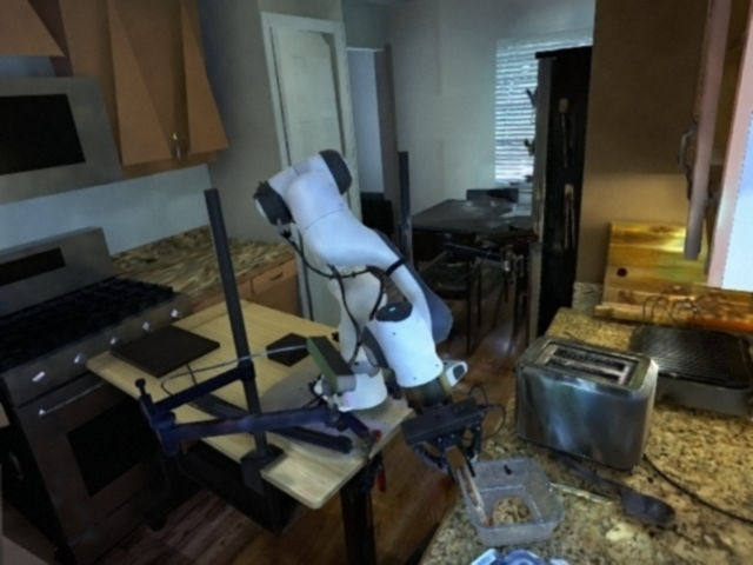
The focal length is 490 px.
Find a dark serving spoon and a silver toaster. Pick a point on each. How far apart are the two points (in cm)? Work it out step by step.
Dark serving spoon: at (641, 507), depth ≈ 91.4 cm
Silver toaster: at (600, 417), depth ≈ 96.5 cm
Offset across the image ≈ 16.4 cm
Depth offset = 96.5 - 91.4 = 5.1 cm
Distance = √(offset across the image² + depth offset²) = √(16.4² + 5.1²) = 17.2 cm
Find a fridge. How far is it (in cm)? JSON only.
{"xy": [537, 252], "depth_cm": 177.9}
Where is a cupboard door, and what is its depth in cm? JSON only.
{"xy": [714, 30], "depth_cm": 62.6}
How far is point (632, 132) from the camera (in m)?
1.47
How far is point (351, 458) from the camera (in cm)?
123.4
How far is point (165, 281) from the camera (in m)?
2.38
